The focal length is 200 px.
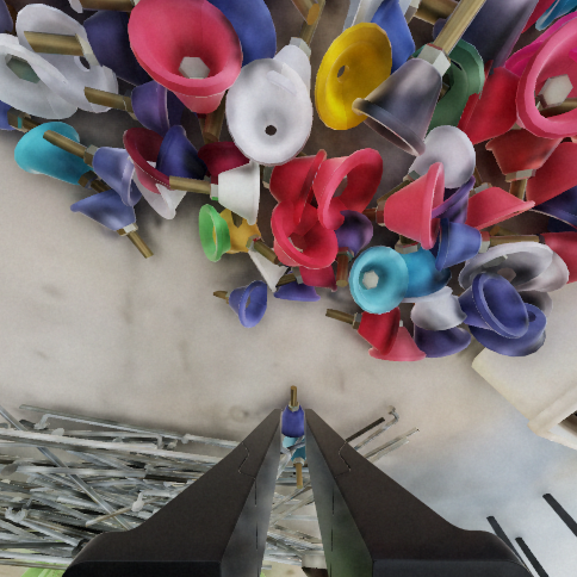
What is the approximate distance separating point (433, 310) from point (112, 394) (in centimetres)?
19.0

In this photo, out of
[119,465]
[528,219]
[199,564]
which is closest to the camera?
[199,564]

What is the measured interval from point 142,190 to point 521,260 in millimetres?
151

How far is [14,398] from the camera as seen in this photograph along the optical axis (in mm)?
134

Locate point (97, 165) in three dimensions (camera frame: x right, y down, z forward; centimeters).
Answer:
(-6.5, -4.2, 7.0)

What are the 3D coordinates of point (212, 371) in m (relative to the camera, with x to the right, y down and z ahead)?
(-0.046, 0.051, 0.125)

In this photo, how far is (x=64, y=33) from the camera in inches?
2.42

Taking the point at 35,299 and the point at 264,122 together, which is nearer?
the point at 264,122

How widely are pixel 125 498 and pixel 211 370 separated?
120mm

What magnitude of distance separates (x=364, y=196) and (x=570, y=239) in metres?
0.086

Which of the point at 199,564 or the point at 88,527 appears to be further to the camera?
the point at 88,527

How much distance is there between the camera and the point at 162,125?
6.5cm

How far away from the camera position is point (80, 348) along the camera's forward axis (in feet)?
0.391

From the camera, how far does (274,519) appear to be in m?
0.139

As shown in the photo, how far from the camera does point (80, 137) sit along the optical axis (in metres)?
0.080

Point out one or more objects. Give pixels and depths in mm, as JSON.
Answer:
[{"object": "red flared cup", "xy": [314, 241], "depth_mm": 78}, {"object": "pinkish-red flared cup", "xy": [548, 68], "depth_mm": 57}]

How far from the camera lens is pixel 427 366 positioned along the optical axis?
0.122 m

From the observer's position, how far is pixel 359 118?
66 mm
